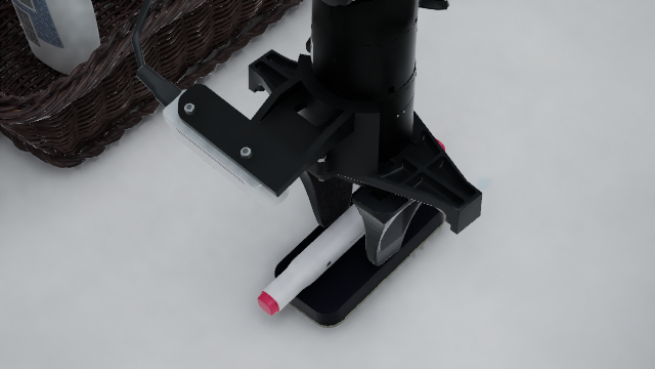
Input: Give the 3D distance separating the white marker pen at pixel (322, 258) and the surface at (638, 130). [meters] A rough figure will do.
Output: They're about 0.2 m apart.
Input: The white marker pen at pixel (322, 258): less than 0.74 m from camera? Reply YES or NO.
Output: NO
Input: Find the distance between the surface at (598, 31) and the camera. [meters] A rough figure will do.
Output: The camera is 1.4 m from the surface at (598, 31).
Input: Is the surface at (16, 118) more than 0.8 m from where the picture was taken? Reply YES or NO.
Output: YES
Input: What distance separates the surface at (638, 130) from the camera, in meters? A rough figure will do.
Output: Close to 1.3 m.
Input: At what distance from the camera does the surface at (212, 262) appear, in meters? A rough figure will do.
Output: Roughly 1.3 m from the viewpoint.
